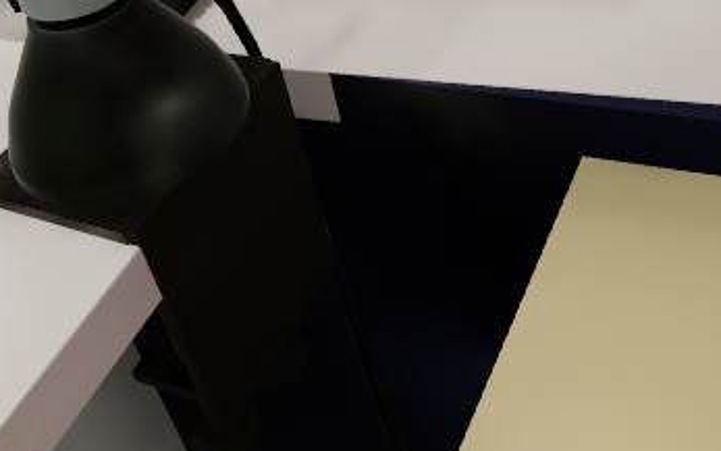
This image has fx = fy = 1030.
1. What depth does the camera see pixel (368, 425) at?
54.9cm.
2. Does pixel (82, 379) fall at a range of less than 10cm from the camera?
No.
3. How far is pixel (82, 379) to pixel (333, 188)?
18.0cm.
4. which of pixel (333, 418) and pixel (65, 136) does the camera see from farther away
Pixel (333, 418).
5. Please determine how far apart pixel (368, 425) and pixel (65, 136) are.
31.6cm.
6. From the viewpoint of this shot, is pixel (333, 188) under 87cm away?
Yes.
